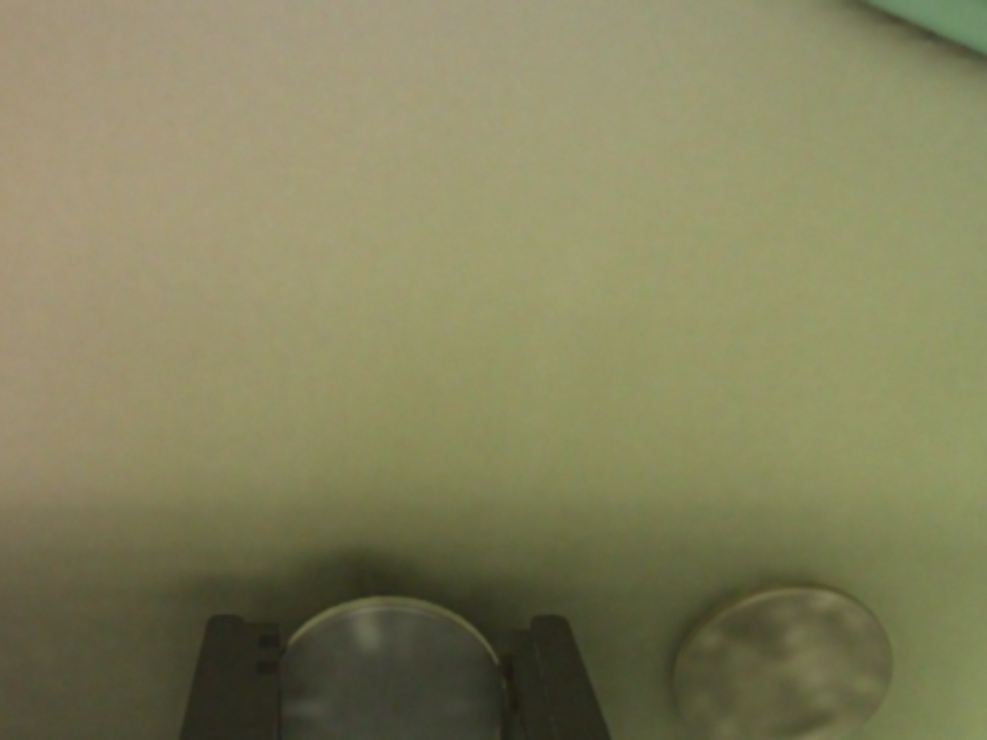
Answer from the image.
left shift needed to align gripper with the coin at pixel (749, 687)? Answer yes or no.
No
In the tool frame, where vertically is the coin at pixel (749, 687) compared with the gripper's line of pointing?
0.8 centimeters down
